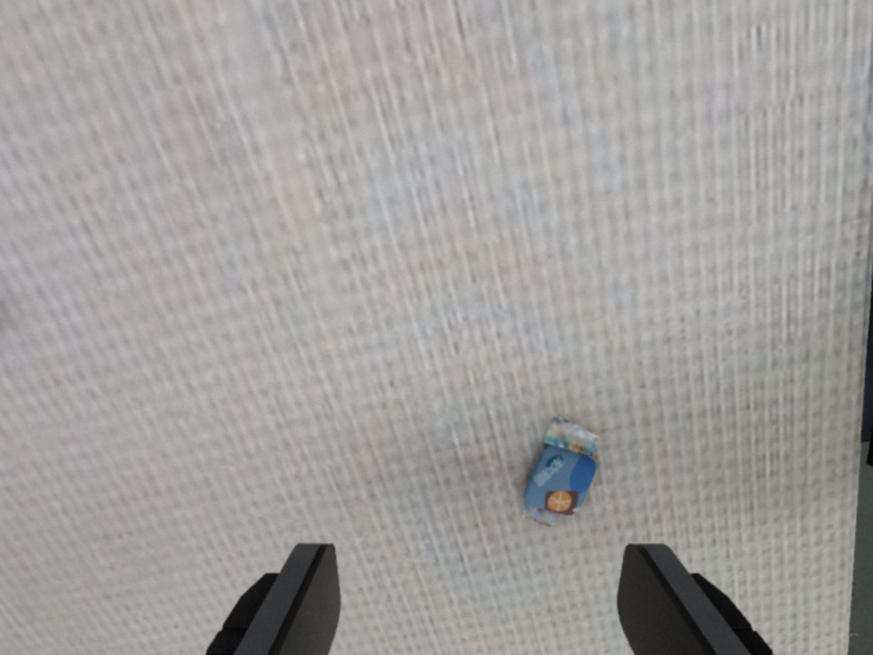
- how far the small blue packet from gripper fingers
Answer in cm.
= 14.0
- how far is the spot at x=479, y=95 in front of gripper along the direction its pointing
Answer in cm.
= 12.6
- vertical offset of the spot at x=479, y=95 from the tool axis in the gripper's own frame? Answer in cm.
= 13.7 up
